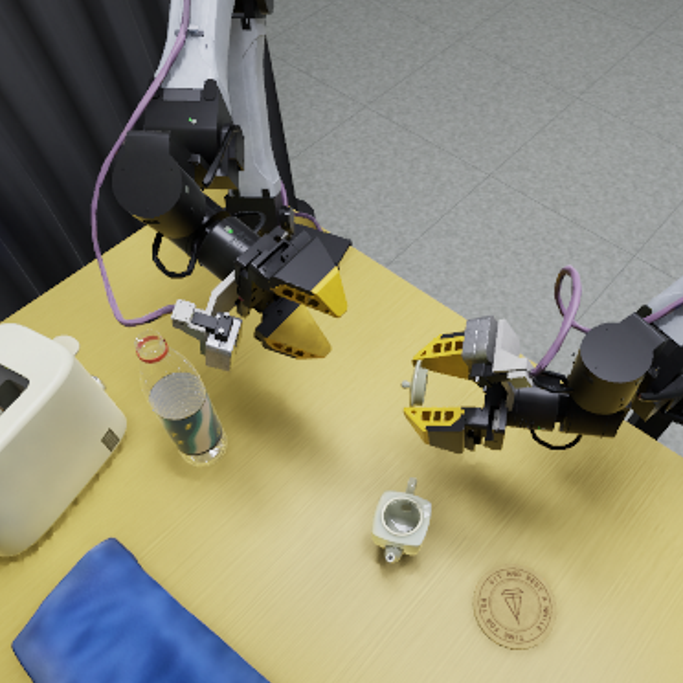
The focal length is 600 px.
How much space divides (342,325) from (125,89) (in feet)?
2.46

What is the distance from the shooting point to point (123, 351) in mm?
909

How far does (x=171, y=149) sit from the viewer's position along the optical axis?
0.53 metres

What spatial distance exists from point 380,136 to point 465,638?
6.646 ft

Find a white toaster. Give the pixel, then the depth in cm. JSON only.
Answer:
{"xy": [10, 496], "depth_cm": 67.0}

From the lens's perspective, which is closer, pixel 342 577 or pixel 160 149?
pixel 160 149

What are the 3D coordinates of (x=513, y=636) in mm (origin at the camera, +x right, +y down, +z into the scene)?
(192, 330, 613)

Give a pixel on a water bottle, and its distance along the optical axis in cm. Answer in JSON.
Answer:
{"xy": [191, 436], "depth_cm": 71.5}

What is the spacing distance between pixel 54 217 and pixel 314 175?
1088mm

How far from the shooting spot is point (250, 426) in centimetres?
81.5

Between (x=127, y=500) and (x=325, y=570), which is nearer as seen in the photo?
(x=325, y=570)

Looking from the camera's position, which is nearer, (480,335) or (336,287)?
(480,335)

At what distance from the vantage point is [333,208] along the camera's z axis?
2.14 meters

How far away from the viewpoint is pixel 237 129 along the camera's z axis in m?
0.61

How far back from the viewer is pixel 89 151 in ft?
4.43

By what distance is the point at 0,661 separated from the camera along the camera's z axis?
26.03 inches

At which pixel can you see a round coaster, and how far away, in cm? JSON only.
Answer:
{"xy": [522, 604], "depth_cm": 63.3}

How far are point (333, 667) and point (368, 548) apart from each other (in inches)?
5.52

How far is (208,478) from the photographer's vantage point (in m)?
0.77

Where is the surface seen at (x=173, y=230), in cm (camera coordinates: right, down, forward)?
(-14.2, -9.1, 55.7)

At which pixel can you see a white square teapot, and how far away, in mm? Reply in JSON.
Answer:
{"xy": [393, 520], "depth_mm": 709}
